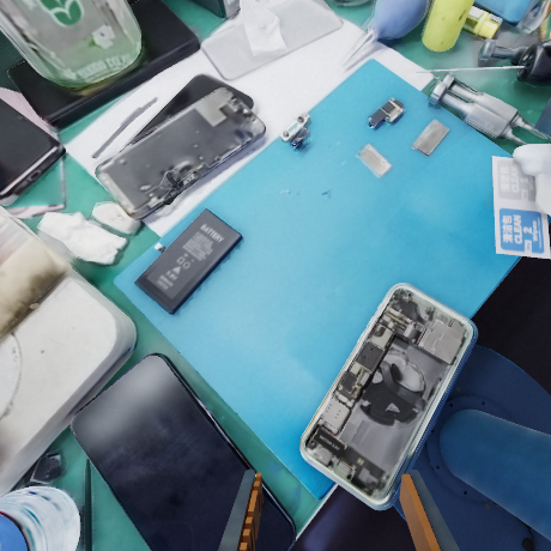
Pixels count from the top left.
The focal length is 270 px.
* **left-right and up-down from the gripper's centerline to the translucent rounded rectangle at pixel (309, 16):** 1.0 centimeters to the left, 32.3 centimeters up
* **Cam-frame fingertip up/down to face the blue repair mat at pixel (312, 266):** Up
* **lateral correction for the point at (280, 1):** Left
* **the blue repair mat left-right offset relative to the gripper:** 0.8 centimeters to the left
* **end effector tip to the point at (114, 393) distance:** 16.6 centimeters
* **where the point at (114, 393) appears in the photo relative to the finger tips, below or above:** Above
